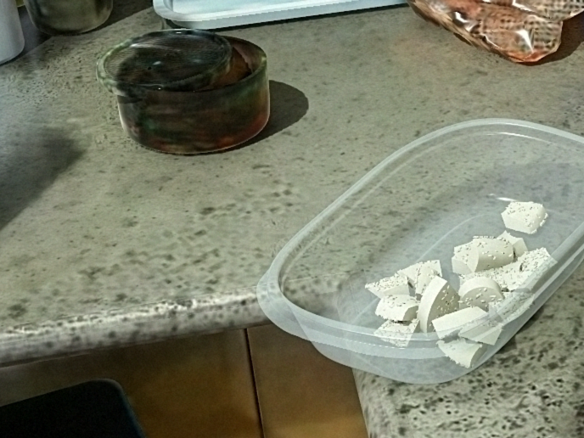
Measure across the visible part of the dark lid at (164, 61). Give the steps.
Physical size ≈ 10.0 cm
Opposite edges: (95, 72), (233, 52)
Size in the image = sqrt((233 - 95)^2 + (72 - 52)^2) = 139 px
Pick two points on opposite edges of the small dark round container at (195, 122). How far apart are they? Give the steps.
Physical size ≈ 10.9 cm
Opposite edges: (137, 142), (267, 69)
Size in the image = sqrt((267 - 137)^2 + (142 - 69)^2) = 149 px
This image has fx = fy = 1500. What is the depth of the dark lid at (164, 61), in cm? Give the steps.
Depth = focal length * physical size / size in the image = 1500 * 10.0 / 139 = 107.9 cm
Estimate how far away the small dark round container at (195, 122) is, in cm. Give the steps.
Depth = focal length * physical size / size in the image = 1500 * 10.9 / 149 = 109.7 cm
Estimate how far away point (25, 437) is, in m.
0.83
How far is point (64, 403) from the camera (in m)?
0.86
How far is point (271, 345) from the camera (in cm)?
98.0
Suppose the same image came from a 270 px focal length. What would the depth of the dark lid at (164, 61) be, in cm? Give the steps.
Depth = focal length * physical size / size in the image = 270 * 10.0 / 139 = 19.4 cm
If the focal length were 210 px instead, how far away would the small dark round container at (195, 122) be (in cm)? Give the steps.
Depth = focal length * physical size / size in the image = 210 * 10.9 / 149 = 15.4 cm
